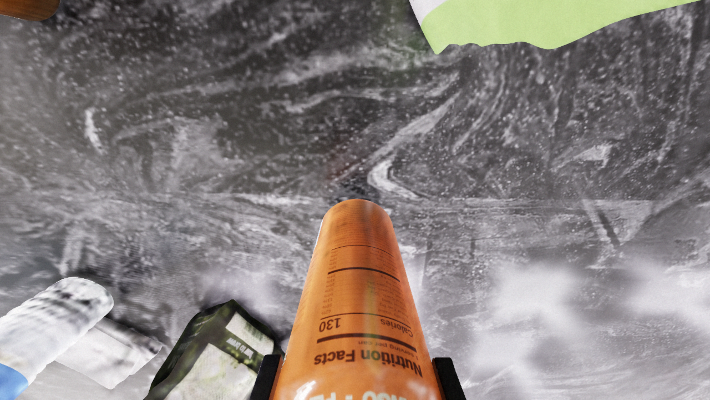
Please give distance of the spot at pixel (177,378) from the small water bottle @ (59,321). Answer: about 140 mm
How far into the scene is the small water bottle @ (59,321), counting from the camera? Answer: about 236 mm
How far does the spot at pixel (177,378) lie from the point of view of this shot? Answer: about 228 mm
